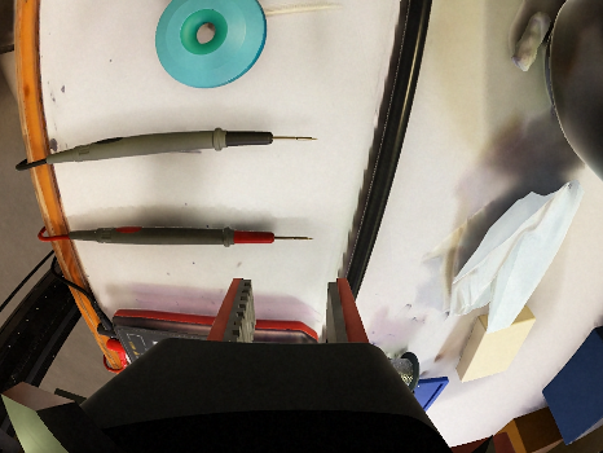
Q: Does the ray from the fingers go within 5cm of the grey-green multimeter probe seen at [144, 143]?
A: no
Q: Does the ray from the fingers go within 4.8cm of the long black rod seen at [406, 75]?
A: no
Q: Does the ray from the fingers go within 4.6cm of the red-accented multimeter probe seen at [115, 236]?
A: no
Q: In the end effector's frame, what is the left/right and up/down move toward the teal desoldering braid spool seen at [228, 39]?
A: left by 2.4cm; up by 9.7cm
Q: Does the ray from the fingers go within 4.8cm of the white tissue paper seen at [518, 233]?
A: no
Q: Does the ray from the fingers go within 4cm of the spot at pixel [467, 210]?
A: no
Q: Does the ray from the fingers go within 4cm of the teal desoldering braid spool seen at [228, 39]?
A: no
